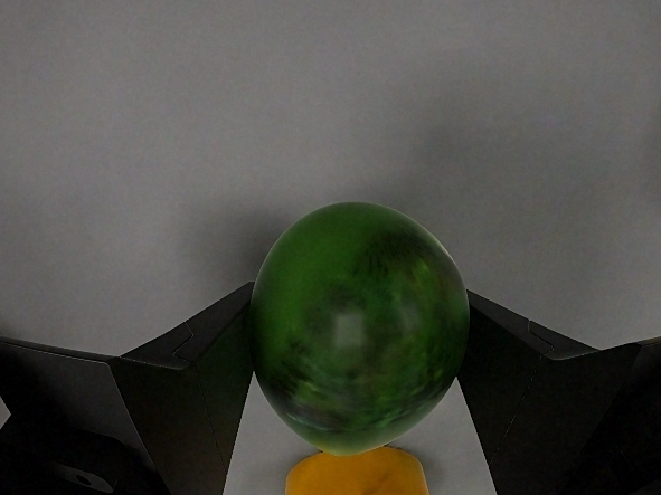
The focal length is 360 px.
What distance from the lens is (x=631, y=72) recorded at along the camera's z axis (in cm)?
11.9

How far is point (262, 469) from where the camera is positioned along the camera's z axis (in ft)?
0.676

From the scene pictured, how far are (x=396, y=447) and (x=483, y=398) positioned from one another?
0.148m

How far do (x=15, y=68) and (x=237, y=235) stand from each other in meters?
0.140

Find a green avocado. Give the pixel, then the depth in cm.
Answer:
[366,291], 6.7 cm

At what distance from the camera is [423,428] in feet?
0.636

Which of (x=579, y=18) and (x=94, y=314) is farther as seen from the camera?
(x=94, y=314)

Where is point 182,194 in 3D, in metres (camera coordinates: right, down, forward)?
(-0.060, -0.021, 0.138)

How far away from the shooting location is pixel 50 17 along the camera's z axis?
103 millimetres

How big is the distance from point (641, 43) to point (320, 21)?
160 mm

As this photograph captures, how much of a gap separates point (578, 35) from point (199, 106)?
16.5 cm

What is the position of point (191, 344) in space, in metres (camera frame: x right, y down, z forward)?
(-0.027, 0.019, 0.065)

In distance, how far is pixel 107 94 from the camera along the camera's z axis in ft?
0.393

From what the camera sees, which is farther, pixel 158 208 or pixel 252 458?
pixel 252 458

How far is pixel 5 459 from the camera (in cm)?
3.4

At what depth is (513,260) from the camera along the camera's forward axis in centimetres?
15.4

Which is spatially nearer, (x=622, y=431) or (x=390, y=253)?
(x=622, y=431)

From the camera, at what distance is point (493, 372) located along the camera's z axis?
3.02 inches
